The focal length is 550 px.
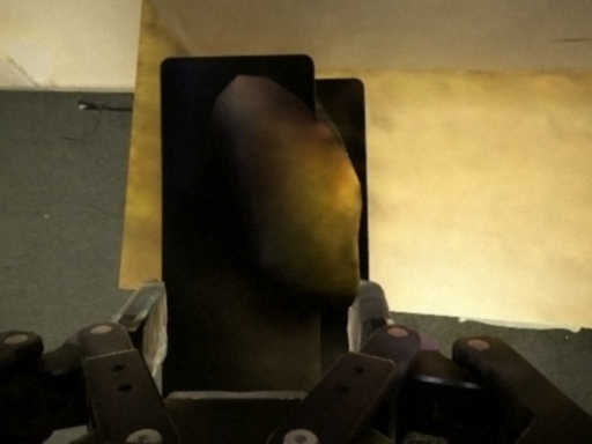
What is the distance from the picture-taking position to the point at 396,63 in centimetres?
33.3

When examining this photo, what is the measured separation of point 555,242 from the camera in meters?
0.38

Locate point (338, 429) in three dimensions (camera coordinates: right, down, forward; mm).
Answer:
(7, 35, 93)

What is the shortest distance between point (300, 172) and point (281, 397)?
7.7 centimetres

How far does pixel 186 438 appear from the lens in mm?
100

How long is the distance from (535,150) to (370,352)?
0.998ft

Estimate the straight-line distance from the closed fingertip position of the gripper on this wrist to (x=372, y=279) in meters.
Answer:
0.21

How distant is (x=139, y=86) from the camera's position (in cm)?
40.7

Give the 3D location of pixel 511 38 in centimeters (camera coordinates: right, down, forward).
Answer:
(11.2, -9.5, 28.7)

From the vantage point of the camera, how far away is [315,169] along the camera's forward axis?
0.567 ft

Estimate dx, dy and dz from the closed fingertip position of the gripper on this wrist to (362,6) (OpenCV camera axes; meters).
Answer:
(0.043, -0.127, 0.061)

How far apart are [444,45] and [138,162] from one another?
22.8cm

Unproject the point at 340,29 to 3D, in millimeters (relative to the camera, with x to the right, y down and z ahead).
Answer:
(23, -98, 282)

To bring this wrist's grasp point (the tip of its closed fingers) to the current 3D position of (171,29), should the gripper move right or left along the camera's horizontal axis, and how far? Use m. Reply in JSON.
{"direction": "left", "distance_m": 0.053}

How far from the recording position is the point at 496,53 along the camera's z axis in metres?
0.31

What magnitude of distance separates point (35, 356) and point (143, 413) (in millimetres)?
50

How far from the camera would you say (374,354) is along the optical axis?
129mm

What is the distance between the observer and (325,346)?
0.21 m

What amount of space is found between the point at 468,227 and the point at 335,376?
0.977ft

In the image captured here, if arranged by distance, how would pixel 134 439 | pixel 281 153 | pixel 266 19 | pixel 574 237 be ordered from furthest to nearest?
pixel 574 237, pixel 266 19, pixel 281 153, pixel 134 439

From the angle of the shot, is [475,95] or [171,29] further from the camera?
[475,95]

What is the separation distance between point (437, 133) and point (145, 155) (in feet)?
0.69

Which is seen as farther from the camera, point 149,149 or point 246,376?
point 149,149

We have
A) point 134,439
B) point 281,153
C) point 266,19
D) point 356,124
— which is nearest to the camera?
point 134,439

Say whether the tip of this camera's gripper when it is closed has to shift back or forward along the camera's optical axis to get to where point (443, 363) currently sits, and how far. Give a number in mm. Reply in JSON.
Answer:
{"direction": "back", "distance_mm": 55}

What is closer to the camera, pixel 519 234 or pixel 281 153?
pixel 281 153

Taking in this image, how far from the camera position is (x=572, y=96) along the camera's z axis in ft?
1.25
